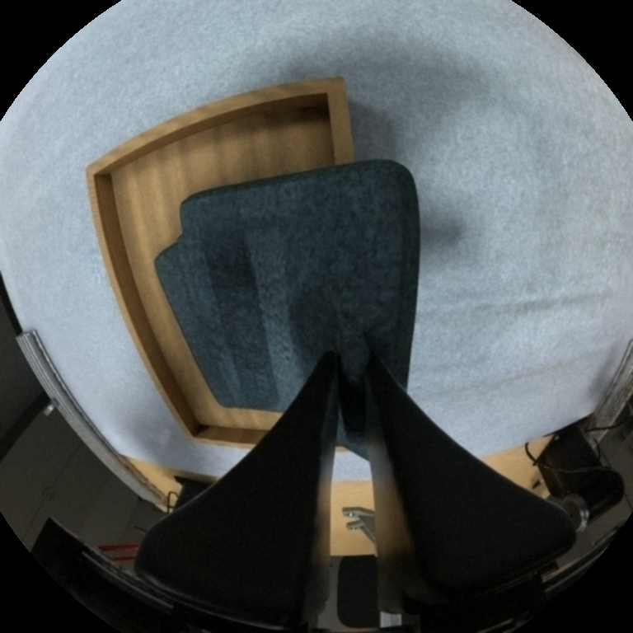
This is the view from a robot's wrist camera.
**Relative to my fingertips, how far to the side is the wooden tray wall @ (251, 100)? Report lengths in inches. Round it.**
left: 2 inches

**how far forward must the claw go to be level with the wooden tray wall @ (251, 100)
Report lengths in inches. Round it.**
~2 inches

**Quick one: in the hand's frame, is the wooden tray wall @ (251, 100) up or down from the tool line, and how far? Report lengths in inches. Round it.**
up: 4 inches

